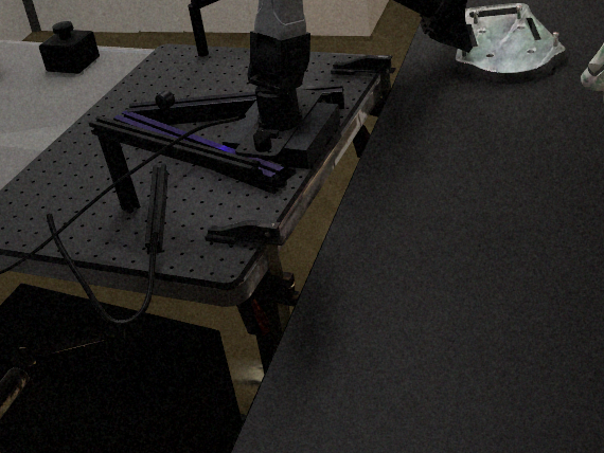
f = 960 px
Query: The emergency stop box at <61, 59>: less than 1.1 metres from camera? Yes or no?
Result: no
Query: Estimate depth: the white plate at <496, 59>. Answer in meters. Roughly is fine.
Result: 1.6
Query: Given the spot at pixel <587, 436> and the spot at pixel <450, 82>, return the one farther from the camera.
Result: spot at pixel <450, 82>
Query: The spot at pixel <54, 173> or the spot at pixel <409, 352>: which one is nearer the camera?
Result: spot at pixel <409, 352>
